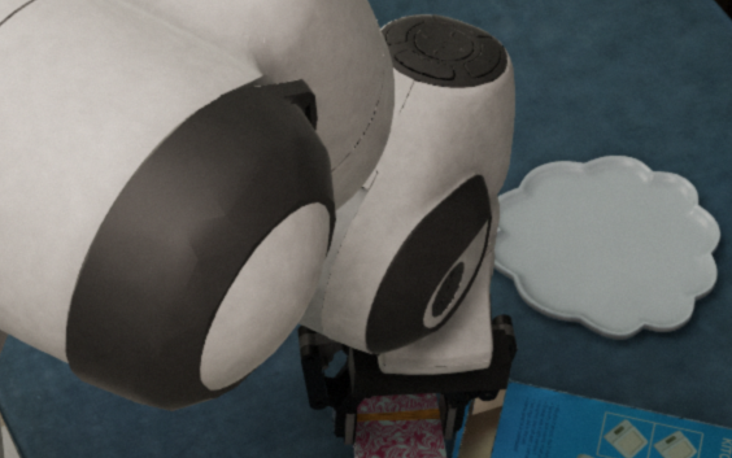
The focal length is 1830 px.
distance camera to the spot at (70, 421):
130 cm.
depth to the spot at (147, 34):
56 cm.
the spot at (151, 149) or the spot at (693, 240) in front:
The spot at (151, 149).
est. distance the spot at (151, 149) to the spot at (147, 34):
5 cm.
distant one of the spot at (431, 201), the spot at (96, 414):
The spot at (96, 414).
the spot at (226, 367) camera distance:
55 cm.
d(the spot at (226, 367), the spot at (96, 414)):
77 cm.
